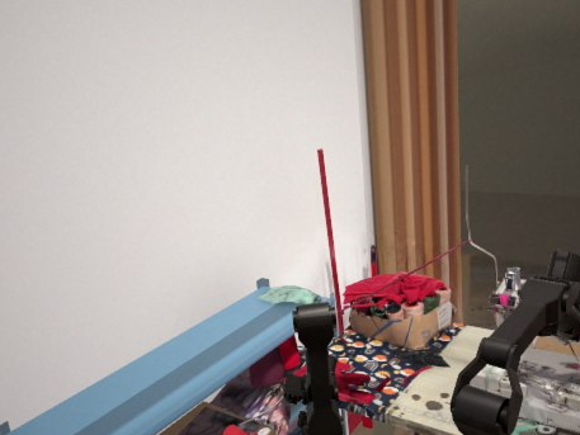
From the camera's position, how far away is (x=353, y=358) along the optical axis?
1.635 metres

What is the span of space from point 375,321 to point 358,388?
259 millimetres

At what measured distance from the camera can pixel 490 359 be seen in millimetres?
767

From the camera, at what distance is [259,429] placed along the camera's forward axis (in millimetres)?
1553

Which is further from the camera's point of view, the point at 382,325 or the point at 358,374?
the point at 382,325

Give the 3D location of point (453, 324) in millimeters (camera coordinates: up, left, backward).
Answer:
(-350, -538, -1780)

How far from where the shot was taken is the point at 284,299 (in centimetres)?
173.6

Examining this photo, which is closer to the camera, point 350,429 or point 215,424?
point 215,424

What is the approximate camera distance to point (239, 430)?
5.051 feet

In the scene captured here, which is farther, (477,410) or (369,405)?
(369,405)

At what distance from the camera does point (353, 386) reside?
1.479 metres

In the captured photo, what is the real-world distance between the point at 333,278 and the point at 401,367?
70.1 cm

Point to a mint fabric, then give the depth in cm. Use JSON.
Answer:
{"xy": [303, 293], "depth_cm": 174.5}

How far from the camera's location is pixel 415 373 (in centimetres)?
151.6

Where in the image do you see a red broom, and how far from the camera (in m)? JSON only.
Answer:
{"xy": [329, 235], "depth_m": 2.144}

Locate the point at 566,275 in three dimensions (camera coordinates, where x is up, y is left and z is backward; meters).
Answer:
(-0.101, -0.479, -0.934)

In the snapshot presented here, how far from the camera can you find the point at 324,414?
1.114 meters

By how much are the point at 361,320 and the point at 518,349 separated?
38.43 inches

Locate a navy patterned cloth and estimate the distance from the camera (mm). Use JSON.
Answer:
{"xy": [359, 351], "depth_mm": 1667}

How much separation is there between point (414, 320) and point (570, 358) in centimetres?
43.7
